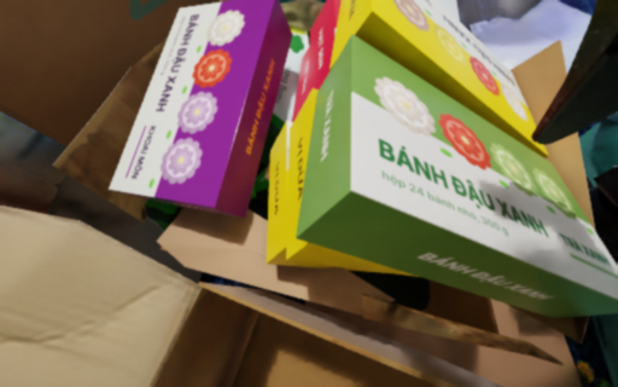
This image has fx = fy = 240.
The estimated depth of the purple product box at pixel (x=203, y=82) from the camera is 25.3 cm.
Measured from the camera, the closer of the green product box at pixel (x=471, y=209) and the yellow product box at pixel (x=279, y=217) is the green product box.
The Euclidean distance from the purple product box at pixel (x=203, y=82) to the surface at (x=529, y=23) measures 133.7 cm.
The range from the camera to the surface at (x=418, y=190) is 10.8 cm.
The vector from the surface at (x=437, y=16) to the green product box at pixel (x=471, y=209) has a length of 21.4 cm.
The depth of the surface at (x=287, y=290) is 24.2 cm.
From the viewpoint of this photo, the surface at (x=173, y=307) is 17.7 cm away.
